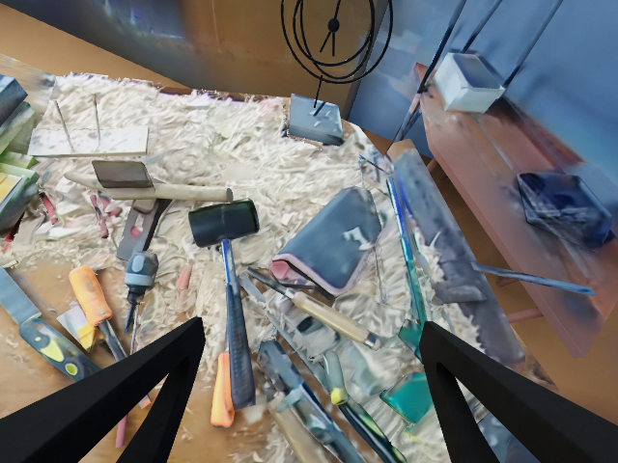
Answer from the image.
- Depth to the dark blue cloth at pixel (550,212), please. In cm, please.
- roughly 88.0 cm
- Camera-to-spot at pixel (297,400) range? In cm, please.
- roughly 33.8 cm
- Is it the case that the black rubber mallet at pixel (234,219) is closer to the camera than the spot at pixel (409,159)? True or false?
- true
